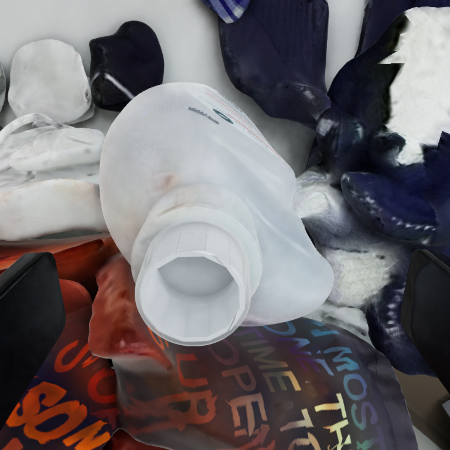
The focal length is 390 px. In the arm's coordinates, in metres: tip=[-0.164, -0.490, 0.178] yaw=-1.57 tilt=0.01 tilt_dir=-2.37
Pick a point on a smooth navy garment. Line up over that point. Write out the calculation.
Smooth navy garment: at (266, 63)
Going straight down, the gripper lands at: (226, 176)
Gap right in the image ≈ 0.039 m
Gap up in the image ≈ 0.059 m
Image right, in the arm's axes = (cos(yaw), sin(yaw)) = (cos(-1.57), sin(-1.57)) = (0.001, -1.000)
Image up, in the arm's axes = (-sin(yaw), cos(yaw)) = (1.000, 0.001)
Move = gap right × image right + gap up × image up = 0.039 × (0.001, -1.000) + 0.059 × (1.000, 0.001) = (0.059, -0.039) m
Goal = tip + move = (-0.164, -0.490) + (0.059, -0.039) = (-0.105, -0.529) m
Distance to move = √(0.059² + (-0.039)²) = 0.071 m
Already lined up (within 0.02 m)? 0.071 ≥ 0.02, so no
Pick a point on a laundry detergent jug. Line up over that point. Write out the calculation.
Laundry detergent jug: at (164, 163)
Going straight down, the gripper lands at: (226, 176)
Gap right in the image ≈ -0.031 m
Gap up in the image ≈ 0.006 m
Image right, in the arm's axes = (cos(yaw), sin(yaw)) = (cos(-1.57), sin(-1.57)) = (0.001, -1.000)
Image up, in the arm's axes = (-sin(yaw), cos(yaw)) = (1.000, 0.001)
Move = gap right × image right + gap up × image up = -0.031 × (0.001, -1.000) + 0.006 × (1.000, 0.001) = (0.006, 0.031) m
Goal = tip + move = (-0.164, -0.490) + (0.006, 0.031) = (-0.158, -0.459) m
Distance to move = √(0.006² + 0.031²) = 0.032 m
Already lined up (within 0.02 m)? 0.032 ≥ 0.02, so no
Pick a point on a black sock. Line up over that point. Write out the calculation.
Black sock: at (124, 54)
Going straight down, the gripper lands at: (226, 176)
Gap right in the image ≈ -0.090 m
Gap up in the image ≈ 0.067 m
Image right, in the arm's axes = (cos(yaw), sin(yaw)) = (cos(-1.57), sin(-1.57)) = (0.001, -1.000)
Image up, in the arm's axes = (-sin(yaw), cos(yaw)) = (1.000, 0.001)
Move = gap right × image right + gap up × image up = -0.090 × (0.001, -1.000) + 0.067 × (1.000, 0.001) = (0.067, 0.090) m
Goal = tip + move = (-0.164, -0.490) + (0.067, 0.090) = (-0.097, -0.400) m
Distance to move = √(0.067² + 0.090²) = 0.112 m
Already lined up (within 0.02 m)? 0.112 ≥ 0.02, so no
